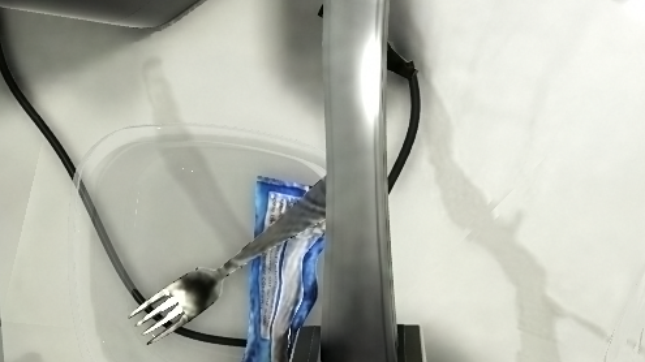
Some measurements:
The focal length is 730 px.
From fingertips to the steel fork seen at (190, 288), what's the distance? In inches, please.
Approx. 11.1 in.
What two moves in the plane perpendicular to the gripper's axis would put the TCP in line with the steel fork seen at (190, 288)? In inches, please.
4.4 in left; 3.9 in down.
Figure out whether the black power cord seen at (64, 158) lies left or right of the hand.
Left.
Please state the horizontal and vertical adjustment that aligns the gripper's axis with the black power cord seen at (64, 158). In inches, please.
7.4 in left; 1.1 in down.
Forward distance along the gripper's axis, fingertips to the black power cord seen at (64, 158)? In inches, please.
Approx. 10.6 in.
